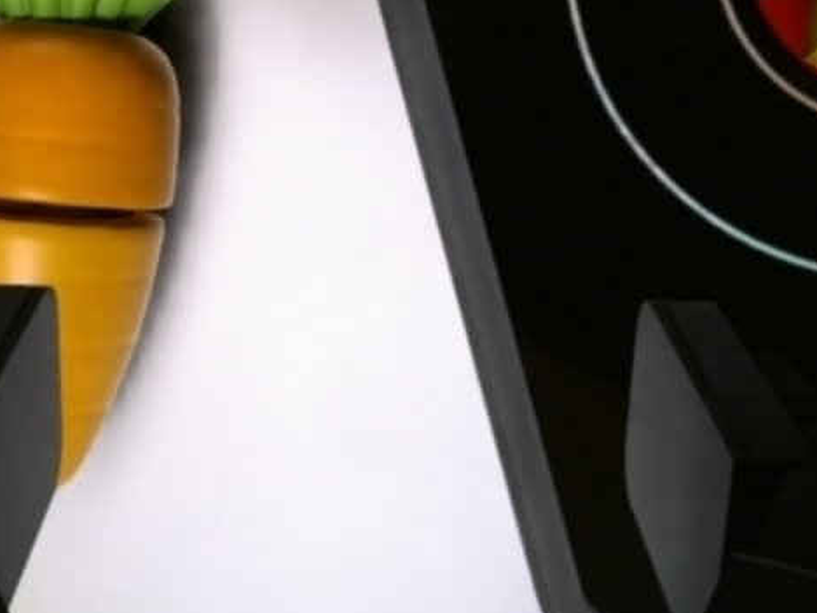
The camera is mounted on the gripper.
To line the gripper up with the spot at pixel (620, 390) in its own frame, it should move 1.7 inches right and 1.5 inches down.
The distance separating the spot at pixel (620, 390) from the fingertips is 4.0 inches.
